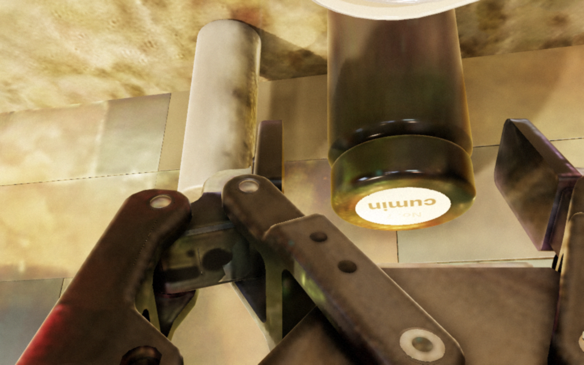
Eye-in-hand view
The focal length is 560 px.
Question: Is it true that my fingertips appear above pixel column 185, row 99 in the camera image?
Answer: No

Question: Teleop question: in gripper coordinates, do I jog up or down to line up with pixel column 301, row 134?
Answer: Down

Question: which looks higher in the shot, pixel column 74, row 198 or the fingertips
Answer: The fingertips

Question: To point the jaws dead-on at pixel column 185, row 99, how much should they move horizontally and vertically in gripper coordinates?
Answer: Left: 0.081 metres, down: 0.024 metres

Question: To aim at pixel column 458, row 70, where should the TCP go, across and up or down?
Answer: Right: 0.027 metres, up: 0.015 metres

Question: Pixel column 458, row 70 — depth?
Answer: 0.190 metres

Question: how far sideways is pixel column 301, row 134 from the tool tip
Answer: Left: 0.024 metres

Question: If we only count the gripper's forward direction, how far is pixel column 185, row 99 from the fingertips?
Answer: 0.103 metres

